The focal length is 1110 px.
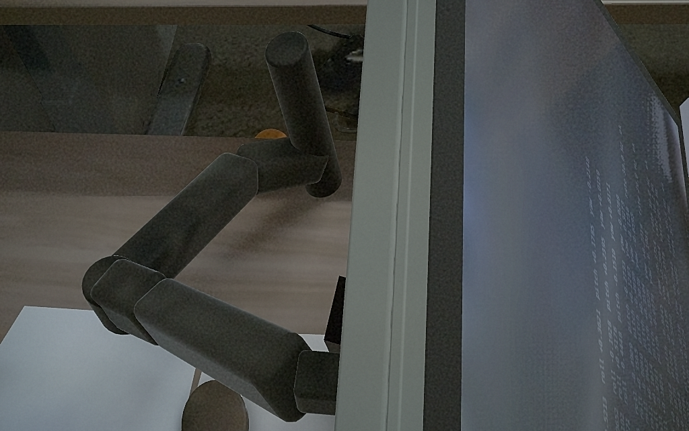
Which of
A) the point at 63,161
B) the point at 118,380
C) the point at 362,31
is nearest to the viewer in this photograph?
the point at 118,380

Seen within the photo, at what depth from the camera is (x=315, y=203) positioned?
105.5 centimetres

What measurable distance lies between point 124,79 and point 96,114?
28.9 cm

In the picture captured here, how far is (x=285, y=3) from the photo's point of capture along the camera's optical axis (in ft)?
3.166

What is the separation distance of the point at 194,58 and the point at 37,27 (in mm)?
616

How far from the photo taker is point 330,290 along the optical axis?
3.281ft

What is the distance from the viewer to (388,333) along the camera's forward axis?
40.8cm

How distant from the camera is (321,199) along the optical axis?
1.057m

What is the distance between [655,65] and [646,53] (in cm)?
3.3

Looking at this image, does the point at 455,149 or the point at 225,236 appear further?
the point at 225,236

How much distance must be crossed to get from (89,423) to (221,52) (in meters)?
1.307

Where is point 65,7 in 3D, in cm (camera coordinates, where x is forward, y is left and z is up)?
(100.2, 25.2, 18.8)

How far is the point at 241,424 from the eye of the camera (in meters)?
0.926

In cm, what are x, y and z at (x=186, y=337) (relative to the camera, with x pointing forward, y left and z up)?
(68.9, 9.8, -7.5)

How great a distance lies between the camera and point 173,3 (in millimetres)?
985

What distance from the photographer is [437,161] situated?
1.534 feet

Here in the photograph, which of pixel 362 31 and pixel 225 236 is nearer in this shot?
pixel 225 236

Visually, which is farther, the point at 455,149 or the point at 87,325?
the point at 87,325

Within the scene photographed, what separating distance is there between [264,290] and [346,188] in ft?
0.424

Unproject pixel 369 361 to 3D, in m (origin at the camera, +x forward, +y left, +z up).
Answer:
(0.407, -0.009, -0.053)

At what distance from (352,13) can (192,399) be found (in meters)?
0.358

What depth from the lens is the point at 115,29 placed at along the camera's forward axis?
75.06 inches

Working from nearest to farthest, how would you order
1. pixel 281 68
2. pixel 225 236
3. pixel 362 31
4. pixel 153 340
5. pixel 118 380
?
pixel 153 340 → pixel 281 68 → pixel 118 380 → pixel 225 236 → pixel 362 31
